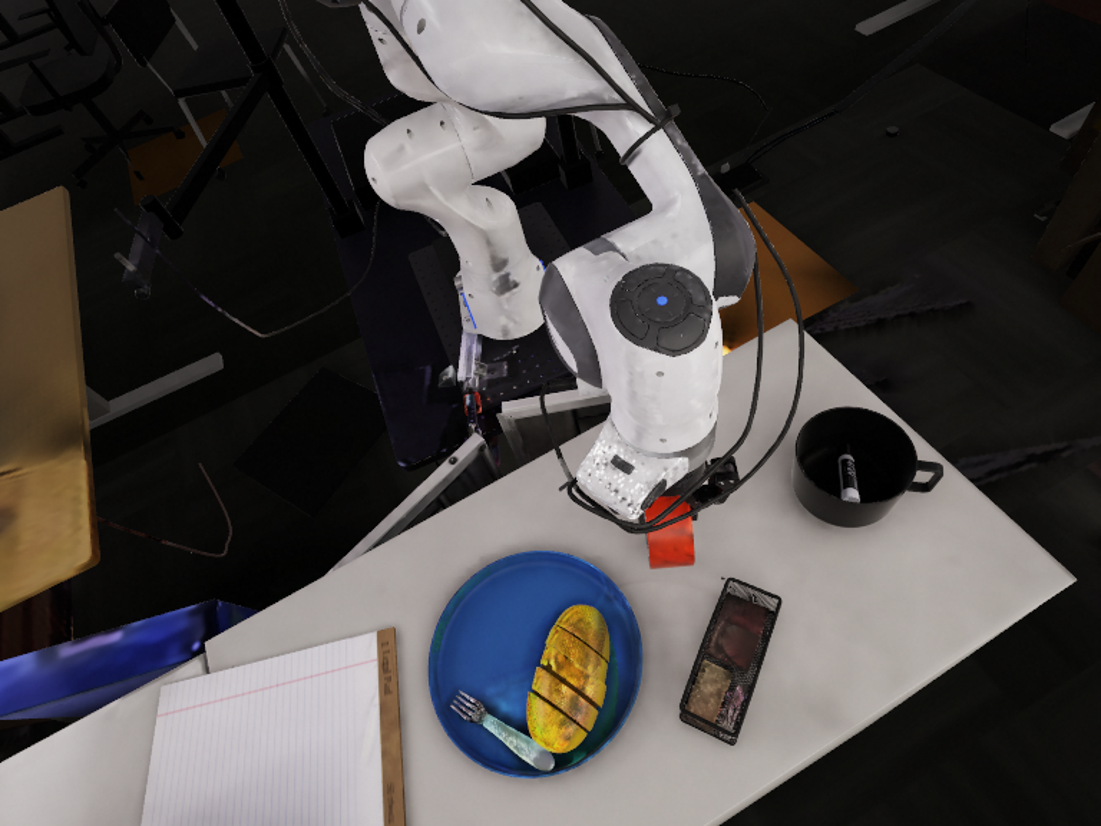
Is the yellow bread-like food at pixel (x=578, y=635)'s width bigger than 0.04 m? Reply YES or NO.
YES
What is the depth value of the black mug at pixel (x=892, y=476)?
It's roughly 0.781 m from the lens.
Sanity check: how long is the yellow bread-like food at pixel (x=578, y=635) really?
It's about 0.153 m long.
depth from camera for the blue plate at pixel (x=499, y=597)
0.799 m from the camera.
